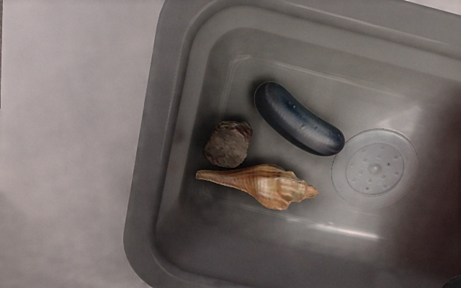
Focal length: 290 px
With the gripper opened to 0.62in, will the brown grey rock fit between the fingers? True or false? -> false
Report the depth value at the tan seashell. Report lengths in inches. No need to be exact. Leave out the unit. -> 7
